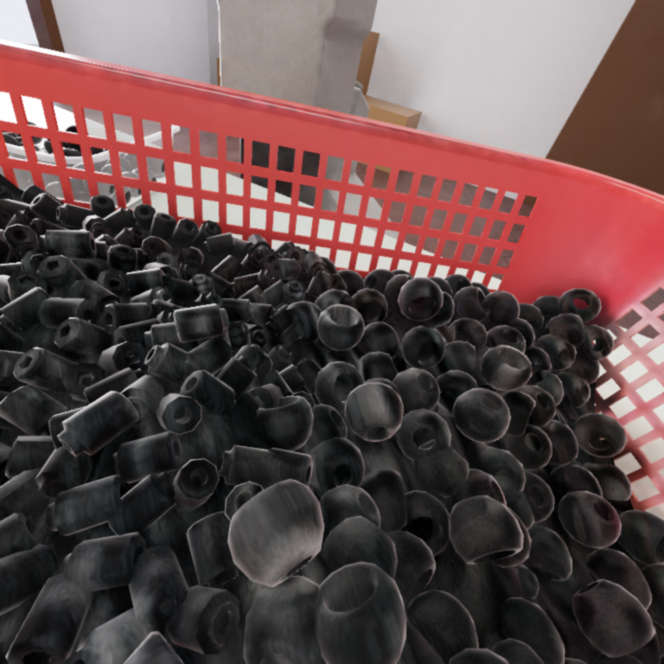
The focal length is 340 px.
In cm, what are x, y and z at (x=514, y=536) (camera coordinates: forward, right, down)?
(8.1, 4.4, 4.9)

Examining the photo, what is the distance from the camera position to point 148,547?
0.227ft

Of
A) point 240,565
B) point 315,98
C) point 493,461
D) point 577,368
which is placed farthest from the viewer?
point 315,98

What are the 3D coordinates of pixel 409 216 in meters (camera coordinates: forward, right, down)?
(0.163, 0.037, -0.056)

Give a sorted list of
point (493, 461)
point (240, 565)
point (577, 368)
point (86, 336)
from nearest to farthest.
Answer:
point (240, 565) < point (86, 336) < point (493, 461) < point (577, 368)

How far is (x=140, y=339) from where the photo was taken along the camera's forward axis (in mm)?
90

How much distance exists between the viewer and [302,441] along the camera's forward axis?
0.09m

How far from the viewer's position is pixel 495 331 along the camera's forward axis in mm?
147

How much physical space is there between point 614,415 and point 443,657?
0.437 ft

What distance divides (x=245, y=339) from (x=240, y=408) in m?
0.03

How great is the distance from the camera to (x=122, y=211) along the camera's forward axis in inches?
5.44

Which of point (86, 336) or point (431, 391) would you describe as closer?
point (86, 336)

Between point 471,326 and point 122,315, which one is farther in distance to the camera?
point 471,326

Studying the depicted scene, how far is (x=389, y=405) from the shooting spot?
9.5 cm

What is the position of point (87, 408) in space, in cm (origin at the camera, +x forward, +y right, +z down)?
(6.9, -5.0, 1.6)

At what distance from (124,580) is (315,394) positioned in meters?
0.07

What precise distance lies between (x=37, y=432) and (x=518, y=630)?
0.13m

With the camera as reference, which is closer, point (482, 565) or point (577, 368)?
point (482, 565)

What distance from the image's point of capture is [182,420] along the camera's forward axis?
81mm

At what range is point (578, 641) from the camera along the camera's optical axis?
4.03 inches

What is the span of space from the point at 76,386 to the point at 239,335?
44 mm

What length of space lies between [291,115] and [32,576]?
0.16m

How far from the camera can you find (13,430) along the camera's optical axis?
0.277 feet
